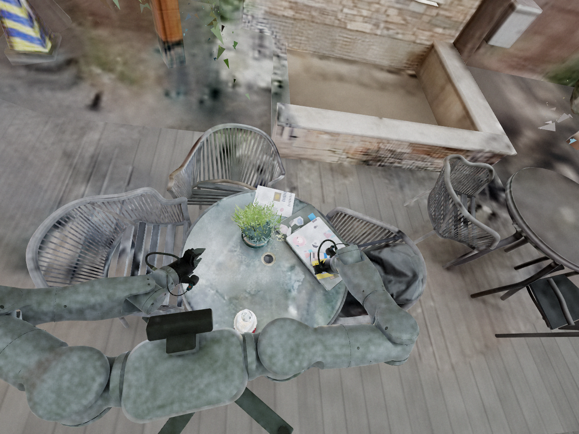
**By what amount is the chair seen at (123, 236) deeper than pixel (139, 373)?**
approx. 96 centimetres

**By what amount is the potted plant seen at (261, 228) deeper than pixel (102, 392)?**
approx. 74 centimetres

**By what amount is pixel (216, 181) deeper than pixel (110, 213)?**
approx. 40 centimetres

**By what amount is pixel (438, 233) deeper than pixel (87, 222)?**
approx. 65 centimetres

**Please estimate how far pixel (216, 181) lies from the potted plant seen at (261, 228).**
approx. 68 centimetres

